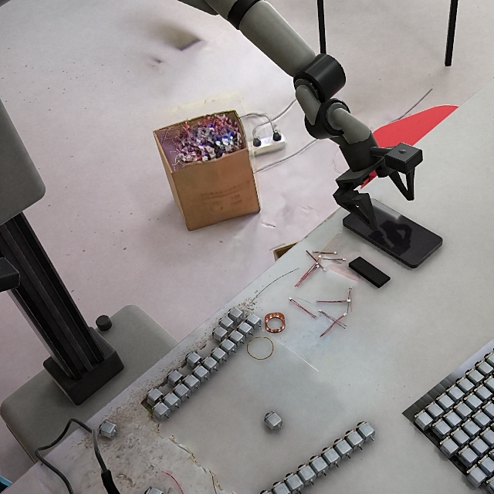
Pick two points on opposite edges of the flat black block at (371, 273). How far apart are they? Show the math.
True size ≈ 6.9 cm
Endpoints: (352, 260), (385, 283)
Size in pixels = √((385 - 352)² + (283 - 260)²) = 40 px
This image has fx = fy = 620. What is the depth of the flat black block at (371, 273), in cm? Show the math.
Depth = focal length × true size / size in pixels = 620 × 6.9 / 40 = 107.0 cm
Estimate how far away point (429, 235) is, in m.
1.049
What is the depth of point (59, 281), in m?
1.359
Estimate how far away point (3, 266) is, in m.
0.767
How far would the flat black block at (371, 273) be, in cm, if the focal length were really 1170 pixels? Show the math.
Depth = focal length × true size / size in pixels = 1170 × 6.9 / 40 = 201.8 cm
